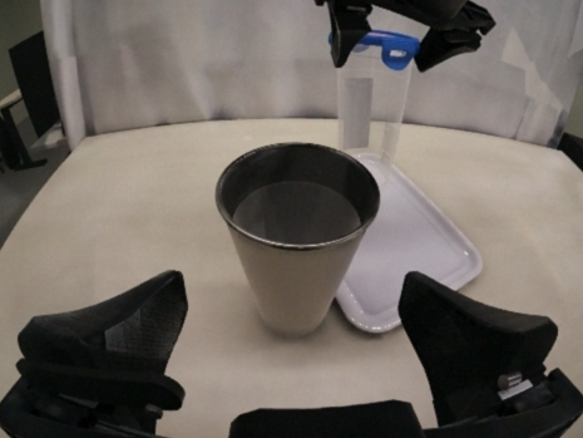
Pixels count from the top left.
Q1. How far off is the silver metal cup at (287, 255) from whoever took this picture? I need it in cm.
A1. Roughly 12.4 cm.

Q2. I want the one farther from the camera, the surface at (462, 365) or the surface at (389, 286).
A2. The farther one is the surface at (389, 286).

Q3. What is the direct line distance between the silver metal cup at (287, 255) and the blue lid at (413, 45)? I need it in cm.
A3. 21.2 cm

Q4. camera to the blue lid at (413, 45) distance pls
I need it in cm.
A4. Its depth is about 19.3 cm.

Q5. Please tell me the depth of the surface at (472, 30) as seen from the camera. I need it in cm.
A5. Roughly 16.3 cm from the viewpoint.

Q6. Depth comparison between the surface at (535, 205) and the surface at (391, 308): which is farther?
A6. The surface at (535, 205) is more distant.

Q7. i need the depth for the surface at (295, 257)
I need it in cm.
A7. 12.5 cm, roughly.

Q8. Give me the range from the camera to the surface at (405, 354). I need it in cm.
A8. 21.5 cm from the camera.

